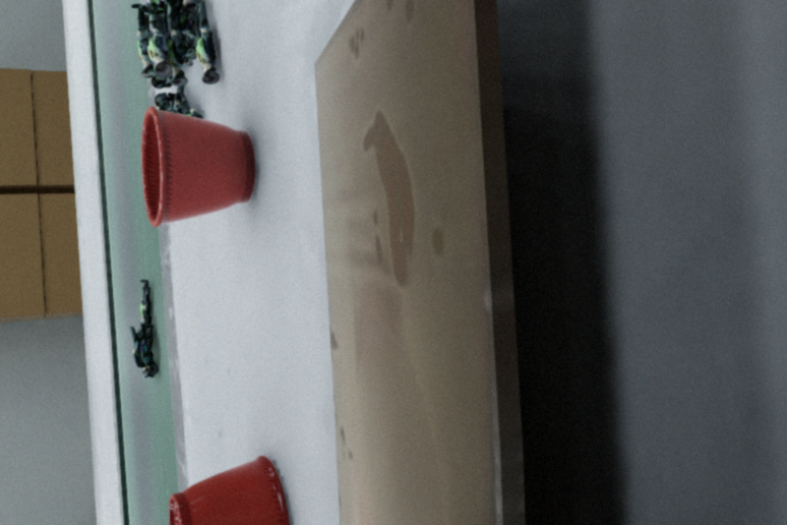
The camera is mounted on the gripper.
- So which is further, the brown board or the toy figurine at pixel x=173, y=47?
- The toy figurine, it's more distant.
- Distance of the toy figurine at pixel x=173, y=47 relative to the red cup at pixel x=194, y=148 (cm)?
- Estimated: 8.0 centimeters.
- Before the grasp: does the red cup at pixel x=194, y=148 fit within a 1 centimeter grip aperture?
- no
